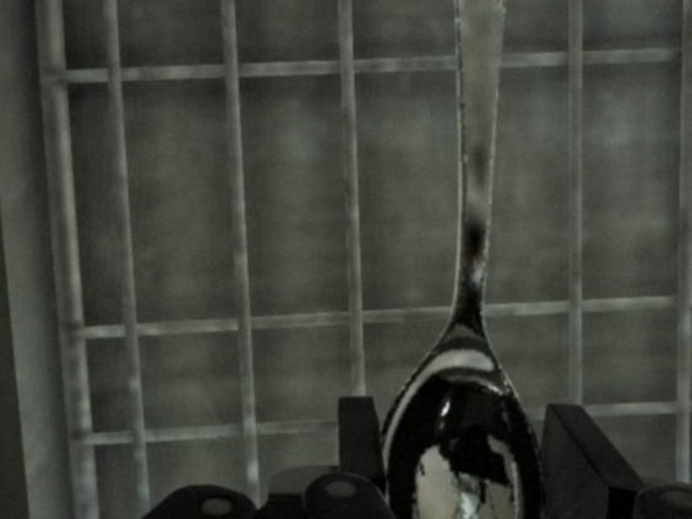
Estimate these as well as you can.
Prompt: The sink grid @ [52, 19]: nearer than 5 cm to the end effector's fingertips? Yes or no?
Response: No

